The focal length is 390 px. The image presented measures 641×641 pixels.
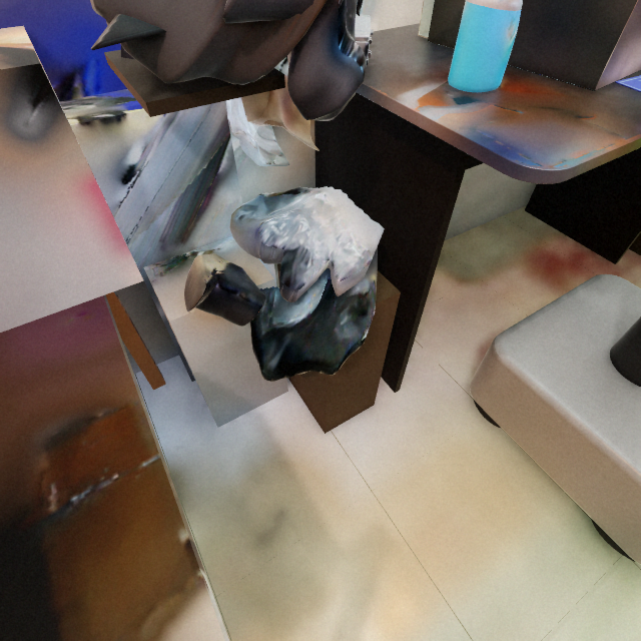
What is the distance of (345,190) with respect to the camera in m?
0.882

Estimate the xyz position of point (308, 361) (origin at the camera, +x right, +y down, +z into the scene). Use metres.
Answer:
(-0.018, 0.065, 0.620)

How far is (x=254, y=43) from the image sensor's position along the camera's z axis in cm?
40.1

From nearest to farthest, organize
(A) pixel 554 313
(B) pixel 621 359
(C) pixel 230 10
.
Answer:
(C) pixel 230 10 < (B) pixel 621 359 < (A) pixel 554 313

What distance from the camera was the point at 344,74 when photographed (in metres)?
0.436

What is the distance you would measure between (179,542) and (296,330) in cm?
34.5

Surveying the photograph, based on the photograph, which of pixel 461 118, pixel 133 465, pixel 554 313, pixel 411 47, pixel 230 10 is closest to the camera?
pixel 230 10

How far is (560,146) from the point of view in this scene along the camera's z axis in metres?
0.478

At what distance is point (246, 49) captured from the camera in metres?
0.405

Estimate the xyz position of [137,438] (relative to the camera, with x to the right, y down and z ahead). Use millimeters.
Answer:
(-239, 154, 504)

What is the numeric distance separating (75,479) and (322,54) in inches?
22.40

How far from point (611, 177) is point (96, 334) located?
5.429ft

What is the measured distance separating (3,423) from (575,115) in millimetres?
889

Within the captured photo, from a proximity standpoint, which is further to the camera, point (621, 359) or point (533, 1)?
point (621, 359)

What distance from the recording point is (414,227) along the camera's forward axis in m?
0.726

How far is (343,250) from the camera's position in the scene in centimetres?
65.2

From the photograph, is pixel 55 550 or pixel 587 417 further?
pixel 587 417

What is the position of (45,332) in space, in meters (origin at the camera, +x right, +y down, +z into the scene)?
(-0.442, 0.019, 0.621)

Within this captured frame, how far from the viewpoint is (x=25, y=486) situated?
465mm

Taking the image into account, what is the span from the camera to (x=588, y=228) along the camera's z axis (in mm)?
1497

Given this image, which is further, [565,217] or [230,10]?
[565,217]

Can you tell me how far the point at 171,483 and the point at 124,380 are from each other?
0.568 feet

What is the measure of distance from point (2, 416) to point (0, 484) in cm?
10.1
